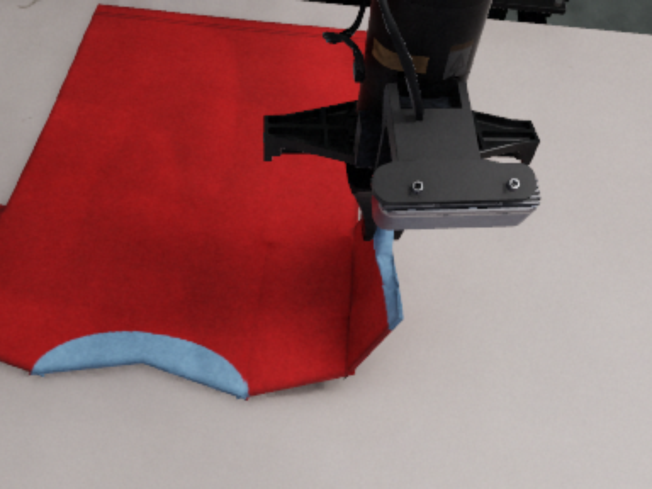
distance from camera to the spot at (607, 77)? (Unit: cm) Tell me briefly.
Depth: 65.1 cm.
depth of the spot at (325, 348) relative to the spot at (464, 85), how much more
(Unit: cm) Answer in a sentence.
I'd say 14.9 cm.
Okay, the spot at (12, 374) versus the spot at (194, 95): which one's closer to the camera? Answer in a sentence.
The spot at (12, 374) is nearer.
I want to know how far the spot at (440, 191) is from the camera. (Unit: cm) Tell me briefly.
Approximately 27.5 cm.
Guess how far the spot at (257, 352) is from the lens. (Unit: cm) Tell me briefly.
Looks like 45.7 cm.
